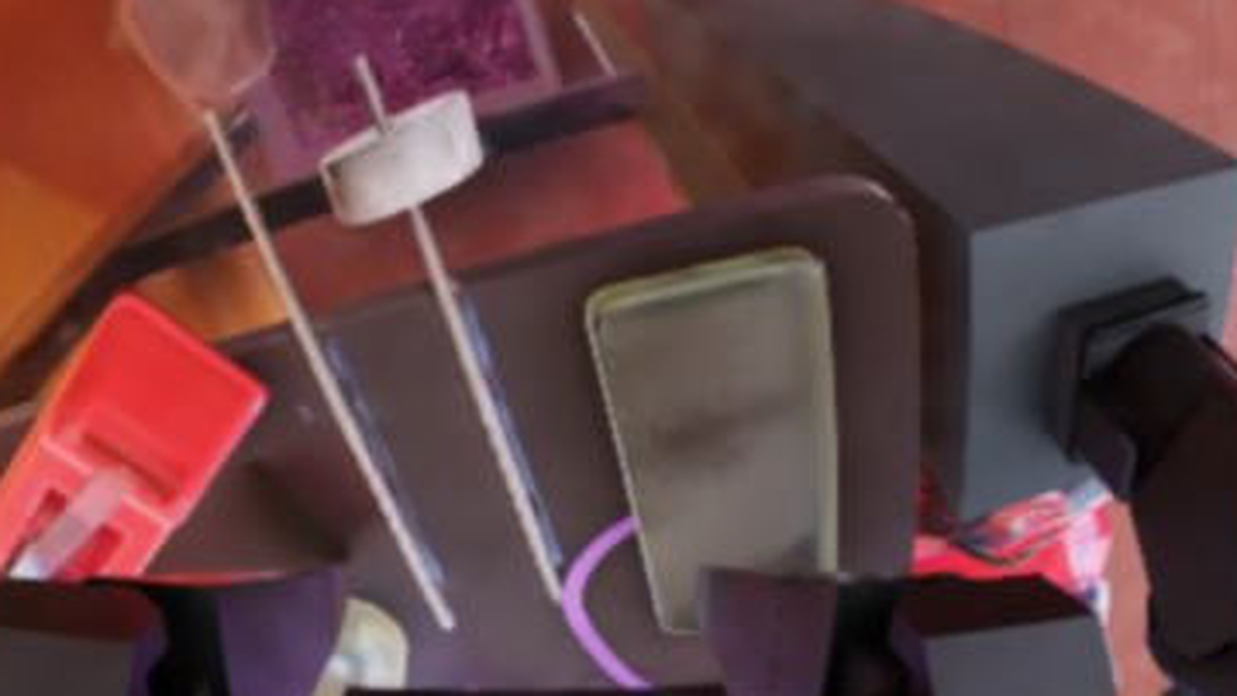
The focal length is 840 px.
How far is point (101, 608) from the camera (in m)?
0.113
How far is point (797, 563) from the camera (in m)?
0.308
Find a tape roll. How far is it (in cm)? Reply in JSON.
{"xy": [377, 174], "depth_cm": 22.2}
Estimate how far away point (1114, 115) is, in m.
0.289
